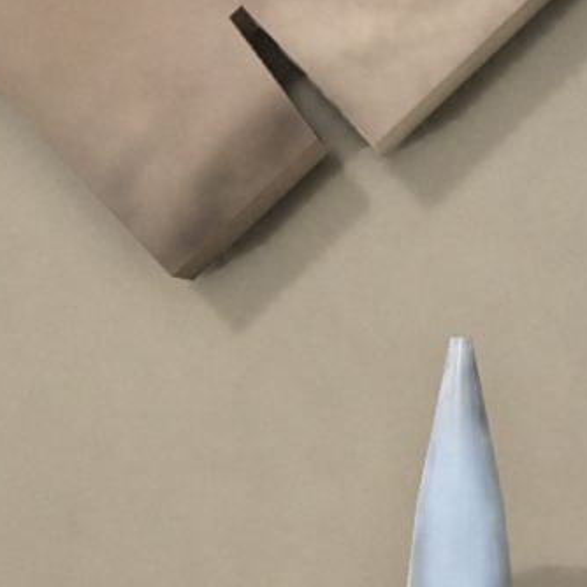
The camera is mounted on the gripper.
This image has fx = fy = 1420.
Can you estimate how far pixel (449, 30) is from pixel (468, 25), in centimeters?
0.2 cm

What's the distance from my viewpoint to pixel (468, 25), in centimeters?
15.4 cm

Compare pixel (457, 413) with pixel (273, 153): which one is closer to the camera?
pixel (457, 413)

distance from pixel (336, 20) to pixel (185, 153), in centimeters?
2.2 cm

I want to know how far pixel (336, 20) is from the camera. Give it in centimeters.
15.6 cm

